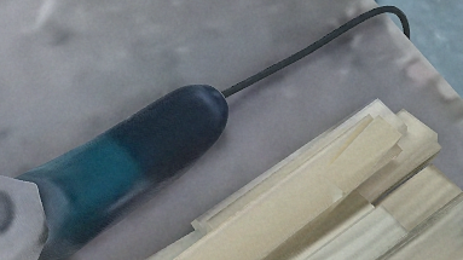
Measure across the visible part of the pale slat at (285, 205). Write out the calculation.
True span ≈ 4.3 cm
Edges: (271, 186), (302, 227)
Span in pixels = √((302 − 271)² + (227 − 186)²) = 51 px
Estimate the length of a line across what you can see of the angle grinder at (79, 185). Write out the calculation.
True span ≈ 7.5 cm
Edges: (65, 153), (101, 233)
Span in pixels = √((101 − 65)² + (233 − 153)²) = 88 px
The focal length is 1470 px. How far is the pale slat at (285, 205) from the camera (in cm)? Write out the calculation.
Depth = focal length × true span / span in pixels = 1470 × 4.3 / 51 = 123.9 cm
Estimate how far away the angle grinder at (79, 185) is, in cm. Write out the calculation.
Depth = focal length × true span / span in pixels = 1470 × 7.5 / 88 = 125.3 cm
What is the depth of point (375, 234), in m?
1.24
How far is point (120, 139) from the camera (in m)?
1.28
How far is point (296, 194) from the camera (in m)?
1.24
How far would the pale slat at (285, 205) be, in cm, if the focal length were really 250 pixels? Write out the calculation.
Depth = focal length × true span / span in pixels = 250 × 4.3 / 51 = 21.1 cm
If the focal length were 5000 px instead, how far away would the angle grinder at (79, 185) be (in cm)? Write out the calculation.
Depth = focal length × true span / span in pixels = 5000 × 7.5 / 88 = 426.1 cm
